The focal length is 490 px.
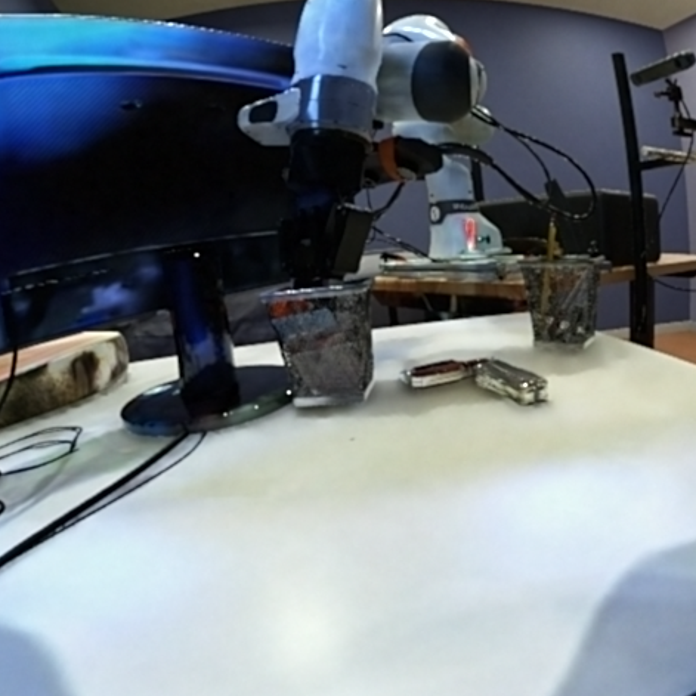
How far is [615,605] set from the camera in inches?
6.05

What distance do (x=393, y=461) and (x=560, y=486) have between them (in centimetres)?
11.2

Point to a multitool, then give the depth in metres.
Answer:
(503, 380), 0.412 metres

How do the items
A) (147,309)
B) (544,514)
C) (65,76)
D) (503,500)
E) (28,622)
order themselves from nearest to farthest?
(28,622) < (544,514) < (503,500) < (65,76) < (147,309)

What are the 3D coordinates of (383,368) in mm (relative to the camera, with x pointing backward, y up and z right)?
(-564, -24, 41)

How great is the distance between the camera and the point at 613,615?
148 millimetres

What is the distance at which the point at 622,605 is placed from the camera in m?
0.152

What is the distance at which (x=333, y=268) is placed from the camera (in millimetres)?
412

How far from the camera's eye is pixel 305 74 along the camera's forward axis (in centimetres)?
40.8

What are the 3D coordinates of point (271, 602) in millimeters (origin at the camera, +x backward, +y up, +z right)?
(-190, -110, -34)

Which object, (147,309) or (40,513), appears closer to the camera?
(40,513)

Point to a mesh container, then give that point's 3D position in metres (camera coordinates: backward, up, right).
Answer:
[368,361], at (-0.460, -0.013, 0.020)

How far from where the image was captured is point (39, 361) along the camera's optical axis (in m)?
0.532

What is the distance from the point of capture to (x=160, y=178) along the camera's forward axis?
1.422 feet

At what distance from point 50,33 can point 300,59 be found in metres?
0.251

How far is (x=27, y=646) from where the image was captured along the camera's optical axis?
155mm

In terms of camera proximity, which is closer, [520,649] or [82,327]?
[520,649]

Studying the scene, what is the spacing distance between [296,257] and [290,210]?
126 mm

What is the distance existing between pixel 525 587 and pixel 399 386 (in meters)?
0.316
